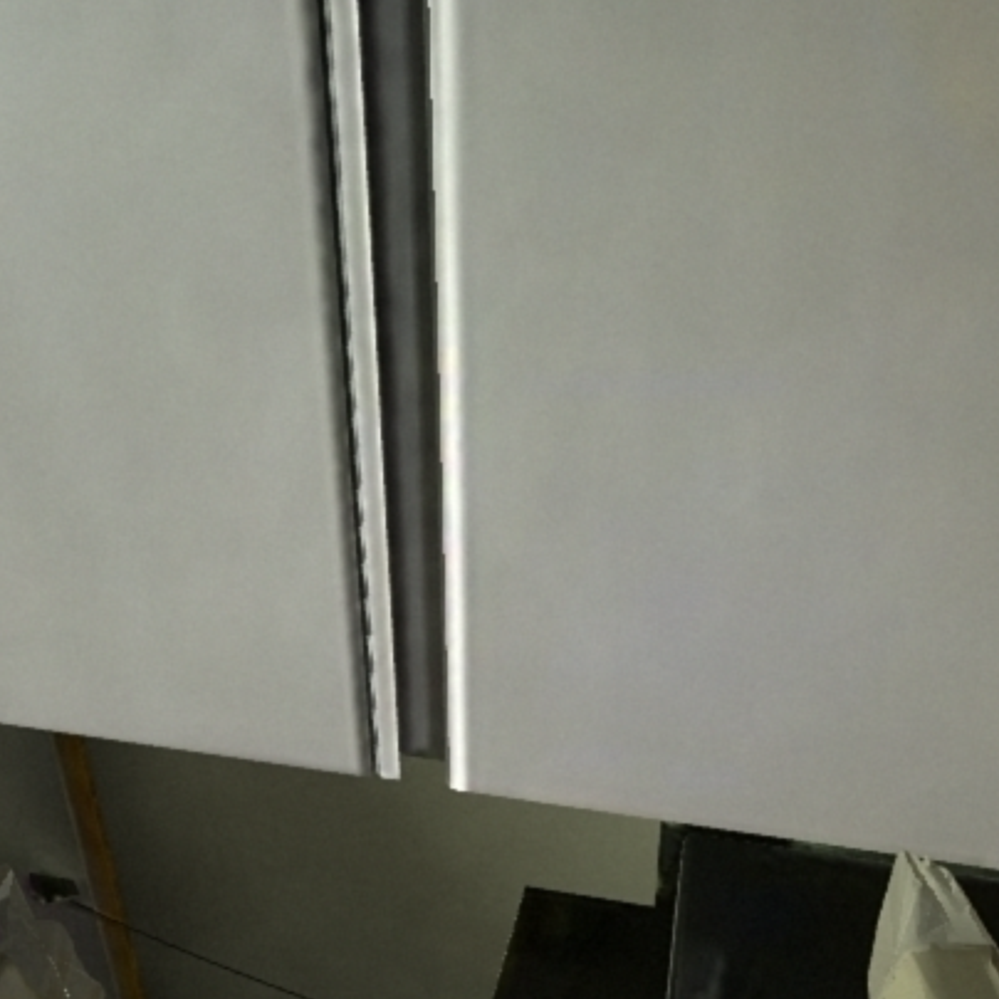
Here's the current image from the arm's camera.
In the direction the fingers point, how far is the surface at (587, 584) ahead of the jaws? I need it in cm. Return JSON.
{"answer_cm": 19.0}
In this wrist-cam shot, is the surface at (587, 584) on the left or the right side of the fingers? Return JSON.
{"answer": "right"}
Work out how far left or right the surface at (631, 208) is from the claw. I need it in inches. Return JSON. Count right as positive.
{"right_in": 1.3}
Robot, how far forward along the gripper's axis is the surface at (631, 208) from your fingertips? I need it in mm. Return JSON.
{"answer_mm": 200}
